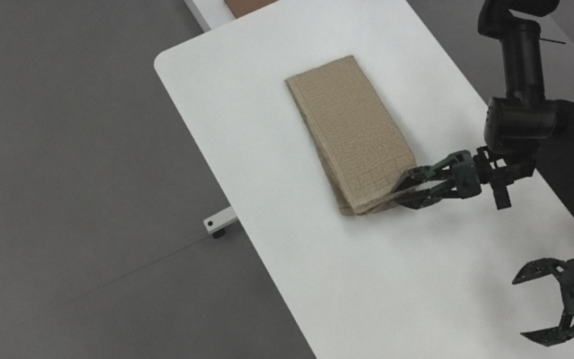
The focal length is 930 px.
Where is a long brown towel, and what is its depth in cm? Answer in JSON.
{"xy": [350, 126], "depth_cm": 201.3}
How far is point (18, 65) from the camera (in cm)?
318.5
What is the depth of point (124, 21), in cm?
325.0
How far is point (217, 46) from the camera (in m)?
2.181
